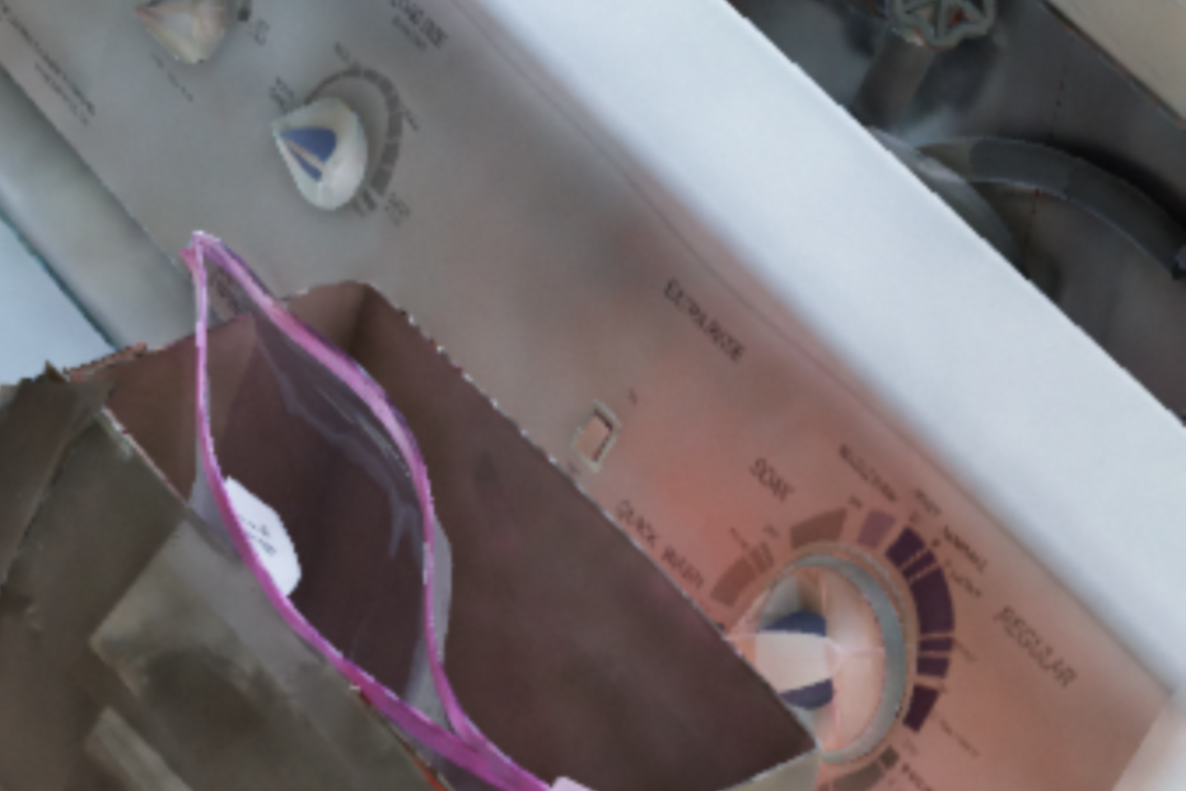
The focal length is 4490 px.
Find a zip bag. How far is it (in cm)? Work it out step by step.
Location: (309, 495)
Edges: (294, 628), (433, 512)
Apparent size = √((433 − 294)² + (628 − 512)²) = 181 px
Physical size ≈ 5.2 cm
Depth = focal length × physical size ÷ apparent size = 4490 × 5.2 ÷ 181 = 129.0 cm
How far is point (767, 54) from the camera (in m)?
1.528
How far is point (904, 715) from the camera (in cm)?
138.4
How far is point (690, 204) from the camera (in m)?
1.467
